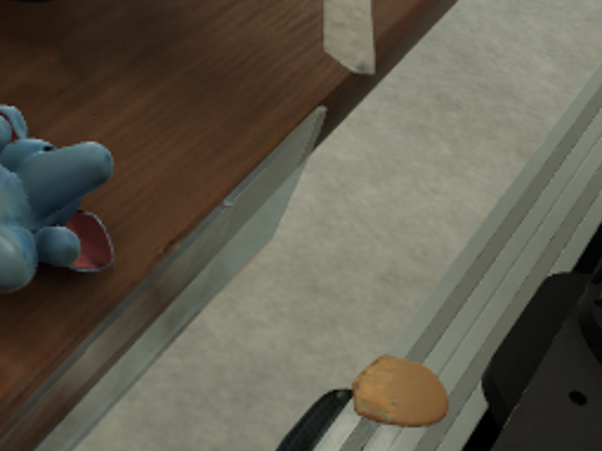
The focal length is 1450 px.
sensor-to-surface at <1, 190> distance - 0.46 metres
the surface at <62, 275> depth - 0.49 metres
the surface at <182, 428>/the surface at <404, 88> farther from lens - the surface at <404, 88>
